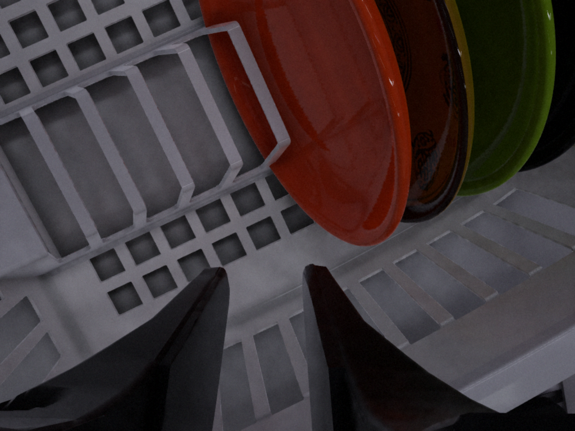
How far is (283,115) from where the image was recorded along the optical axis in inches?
11.47

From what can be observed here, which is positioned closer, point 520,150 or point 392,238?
point 520,150

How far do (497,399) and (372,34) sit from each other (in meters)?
0.125

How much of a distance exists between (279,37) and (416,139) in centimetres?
7.4

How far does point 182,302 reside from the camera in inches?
4.55

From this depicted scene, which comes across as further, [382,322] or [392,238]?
[392,238]

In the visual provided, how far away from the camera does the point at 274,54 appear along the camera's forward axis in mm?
271

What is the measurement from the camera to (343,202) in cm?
26.3

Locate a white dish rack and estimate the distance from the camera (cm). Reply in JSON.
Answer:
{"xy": [73, 303], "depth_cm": 31.0}

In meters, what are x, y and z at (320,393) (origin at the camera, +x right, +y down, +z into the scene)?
(0.006, 0.030, 0.102)

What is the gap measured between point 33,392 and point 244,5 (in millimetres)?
228

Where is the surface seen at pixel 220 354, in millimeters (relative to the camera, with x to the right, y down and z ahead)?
(-16, 33, 140)

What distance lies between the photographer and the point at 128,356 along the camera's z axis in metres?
0.090

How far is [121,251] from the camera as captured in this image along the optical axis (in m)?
0.309

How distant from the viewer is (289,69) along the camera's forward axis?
0.264m

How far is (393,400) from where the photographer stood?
0.073 meters

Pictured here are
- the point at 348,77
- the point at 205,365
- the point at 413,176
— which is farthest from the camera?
the point at 413,176
